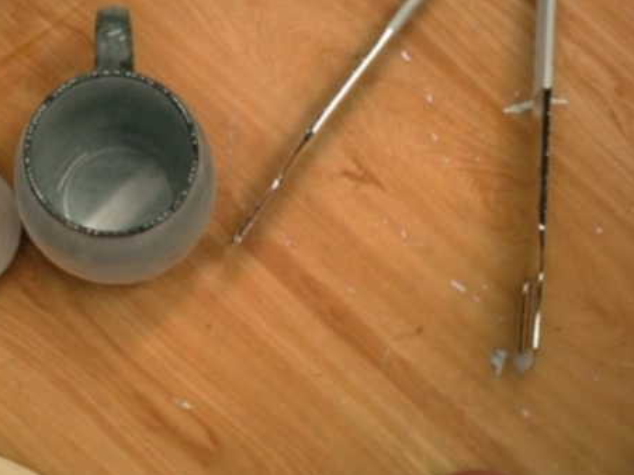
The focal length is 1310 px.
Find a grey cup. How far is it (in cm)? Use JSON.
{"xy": [92, 183], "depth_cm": 67.4}
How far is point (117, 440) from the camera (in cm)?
65.2
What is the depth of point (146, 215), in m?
0.670
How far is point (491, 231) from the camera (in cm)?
67.6
